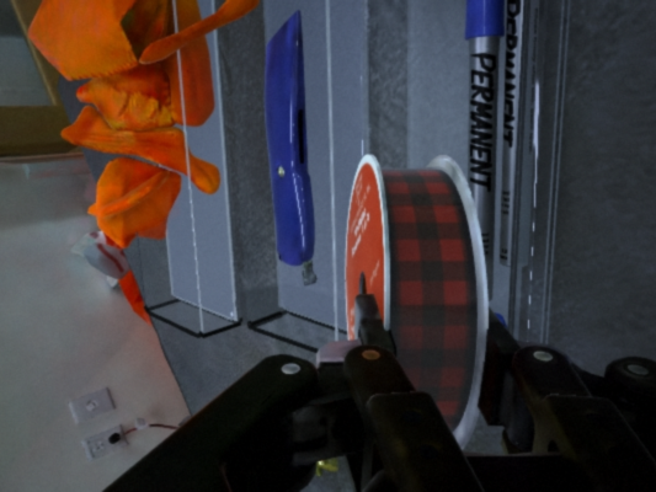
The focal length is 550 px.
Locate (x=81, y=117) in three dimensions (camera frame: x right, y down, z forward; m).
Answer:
(-0.134, -0.070, 0.296)

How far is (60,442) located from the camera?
1539 mm

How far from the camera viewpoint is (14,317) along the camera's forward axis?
63.90 inches

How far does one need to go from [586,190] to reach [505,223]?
38mm

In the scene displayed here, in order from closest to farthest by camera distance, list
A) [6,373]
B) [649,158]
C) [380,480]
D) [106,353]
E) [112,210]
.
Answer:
[380,480], [649,158], [112,210], [6,373], [106,353]

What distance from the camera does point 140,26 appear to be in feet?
0.89

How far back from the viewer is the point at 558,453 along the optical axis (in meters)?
0.10

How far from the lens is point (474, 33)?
0.808ft

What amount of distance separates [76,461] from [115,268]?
574 mm

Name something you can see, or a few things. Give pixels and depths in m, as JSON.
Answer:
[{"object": "orange cloth", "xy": [128, 196], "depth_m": 0.322}]

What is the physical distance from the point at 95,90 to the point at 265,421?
0.25m

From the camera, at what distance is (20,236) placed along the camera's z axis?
174.8 centimetres

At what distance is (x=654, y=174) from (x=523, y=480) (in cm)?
18.7

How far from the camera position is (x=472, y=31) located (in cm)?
24.7

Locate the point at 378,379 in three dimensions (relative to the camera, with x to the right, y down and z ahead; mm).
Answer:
(10, 28, 114)

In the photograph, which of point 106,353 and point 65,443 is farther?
point 106,353

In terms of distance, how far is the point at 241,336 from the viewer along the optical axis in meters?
0.47

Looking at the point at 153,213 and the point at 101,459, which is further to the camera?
the point at 101,459
